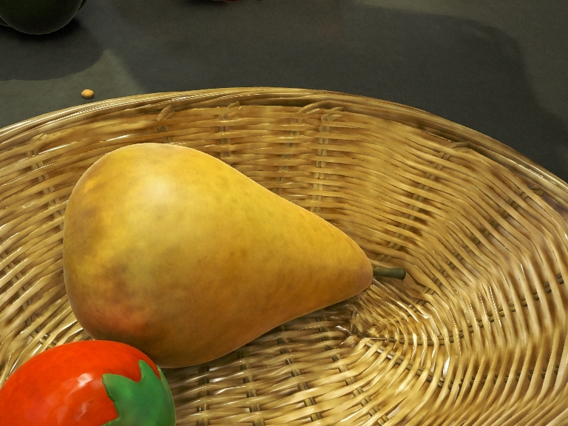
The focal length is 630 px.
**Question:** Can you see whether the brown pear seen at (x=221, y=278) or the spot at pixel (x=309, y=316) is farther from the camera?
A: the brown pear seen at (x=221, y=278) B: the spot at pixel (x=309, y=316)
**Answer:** B

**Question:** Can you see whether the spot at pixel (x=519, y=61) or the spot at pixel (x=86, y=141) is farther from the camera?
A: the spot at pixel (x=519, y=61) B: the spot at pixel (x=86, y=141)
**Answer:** A

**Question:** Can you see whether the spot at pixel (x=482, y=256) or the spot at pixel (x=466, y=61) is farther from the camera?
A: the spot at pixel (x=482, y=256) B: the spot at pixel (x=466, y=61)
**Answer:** B

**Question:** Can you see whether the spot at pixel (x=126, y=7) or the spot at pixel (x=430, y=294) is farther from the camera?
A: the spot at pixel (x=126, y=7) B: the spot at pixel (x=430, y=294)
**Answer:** A

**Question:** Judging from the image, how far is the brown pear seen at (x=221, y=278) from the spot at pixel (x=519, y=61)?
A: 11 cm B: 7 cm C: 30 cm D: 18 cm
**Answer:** C

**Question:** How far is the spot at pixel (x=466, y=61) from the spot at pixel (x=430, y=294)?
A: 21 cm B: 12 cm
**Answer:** A

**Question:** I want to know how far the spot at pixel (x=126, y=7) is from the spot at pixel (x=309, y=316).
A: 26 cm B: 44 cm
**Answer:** A

